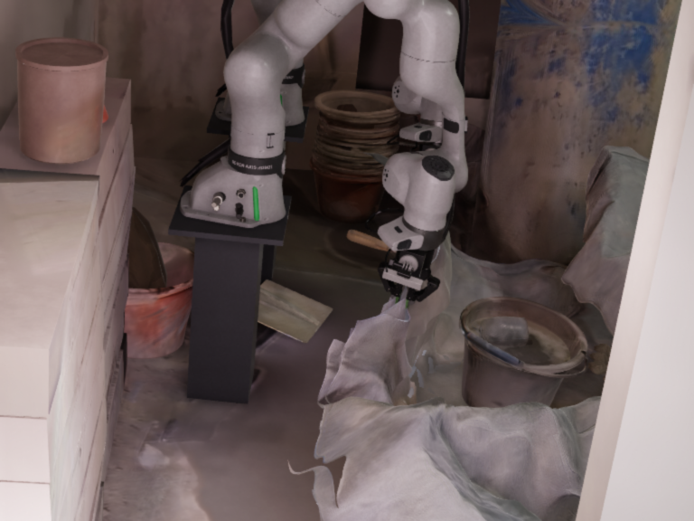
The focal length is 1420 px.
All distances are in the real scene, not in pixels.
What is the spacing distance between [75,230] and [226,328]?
93.4cm

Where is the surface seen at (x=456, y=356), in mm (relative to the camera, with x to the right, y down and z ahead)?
(258, 226, 3326)

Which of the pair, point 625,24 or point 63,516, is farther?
point 625,24

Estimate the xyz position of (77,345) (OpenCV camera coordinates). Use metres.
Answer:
(-0.408, 0.129, 2.145)

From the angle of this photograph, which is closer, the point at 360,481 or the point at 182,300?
the point at 360,481

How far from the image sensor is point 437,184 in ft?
9.108

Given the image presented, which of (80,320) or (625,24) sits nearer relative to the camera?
(80,320)

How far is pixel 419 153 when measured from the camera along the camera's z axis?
113.70 inches

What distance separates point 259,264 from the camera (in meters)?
3.042

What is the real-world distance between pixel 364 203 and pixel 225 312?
1.104 meters

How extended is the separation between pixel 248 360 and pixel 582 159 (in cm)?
113.0

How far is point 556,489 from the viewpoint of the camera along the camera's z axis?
2.689 meters

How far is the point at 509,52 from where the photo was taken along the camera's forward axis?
12.190ft

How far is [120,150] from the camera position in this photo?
279.2 centimetres

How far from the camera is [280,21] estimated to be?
2807 mm

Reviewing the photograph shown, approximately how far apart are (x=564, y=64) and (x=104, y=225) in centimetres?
151.0

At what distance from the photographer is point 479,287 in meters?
3.565
